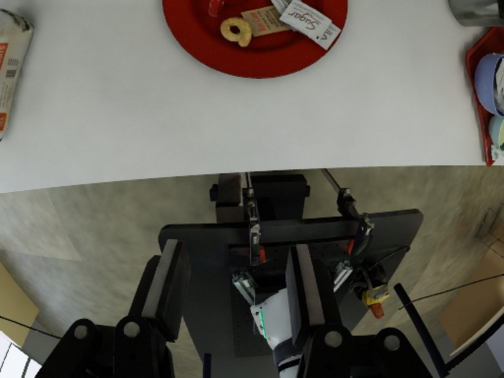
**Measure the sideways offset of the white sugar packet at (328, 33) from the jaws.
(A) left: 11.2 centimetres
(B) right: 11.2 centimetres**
B

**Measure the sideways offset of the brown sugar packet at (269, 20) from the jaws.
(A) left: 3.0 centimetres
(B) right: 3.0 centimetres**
B

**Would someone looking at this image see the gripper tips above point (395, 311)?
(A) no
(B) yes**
B

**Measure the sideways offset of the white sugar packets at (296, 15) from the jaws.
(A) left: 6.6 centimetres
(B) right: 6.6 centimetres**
B

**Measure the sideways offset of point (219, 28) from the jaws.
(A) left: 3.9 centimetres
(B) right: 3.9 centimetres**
A

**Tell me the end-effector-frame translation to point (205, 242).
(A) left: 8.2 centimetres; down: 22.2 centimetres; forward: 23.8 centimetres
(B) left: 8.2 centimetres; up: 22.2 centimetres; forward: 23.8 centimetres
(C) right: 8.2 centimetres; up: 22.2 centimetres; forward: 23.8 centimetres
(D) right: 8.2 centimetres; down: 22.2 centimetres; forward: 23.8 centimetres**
A

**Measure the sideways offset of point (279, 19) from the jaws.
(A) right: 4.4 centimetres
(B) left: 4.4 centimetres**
A

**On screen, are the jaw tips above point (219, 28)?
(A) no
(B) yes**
A

